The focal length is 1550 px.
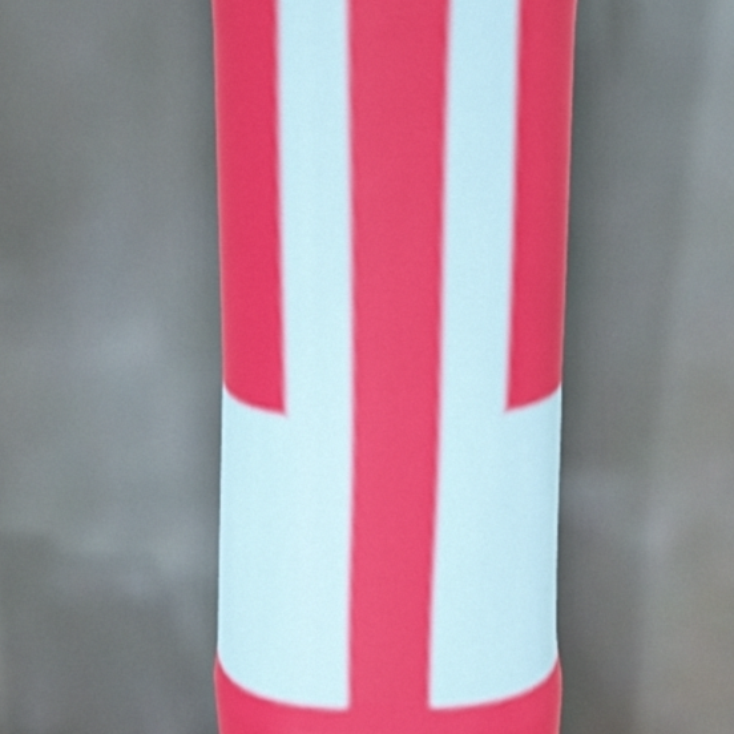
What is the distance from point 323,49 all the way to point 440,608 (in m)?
0.04

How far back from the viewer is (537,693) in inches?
4.15

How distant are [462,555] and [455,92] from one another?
29 mm

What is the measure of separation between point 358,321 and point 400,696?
0.086 ft

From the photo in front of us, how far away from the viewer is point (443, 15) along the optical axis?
87 mm

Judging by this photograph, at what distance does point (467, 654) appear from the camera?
102mm

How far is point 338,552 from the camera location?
3.89 inches

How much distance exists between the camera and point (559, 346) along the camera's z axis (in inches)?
3.90

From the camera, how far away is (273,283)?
0.09m

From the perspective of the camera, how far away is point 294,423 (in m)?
0.10

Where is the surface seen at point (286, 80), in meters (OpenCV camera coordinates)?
(-0.005, -0.016, 0.089)

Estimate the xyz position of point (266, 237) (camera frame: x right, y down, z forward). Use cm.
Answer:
(-0.6, -0.8, 9.3)

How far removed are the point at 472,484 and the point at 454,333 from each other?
1.0cm

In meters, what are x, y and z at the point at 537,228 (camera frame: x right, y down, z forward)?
(0.010, -0.008, 0.094)

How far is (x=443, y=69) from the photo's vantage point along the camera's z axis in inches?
3.48

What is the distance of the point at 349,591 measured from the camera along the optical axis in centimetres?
10.0

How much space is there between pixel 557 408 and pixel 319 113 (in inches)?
1.00
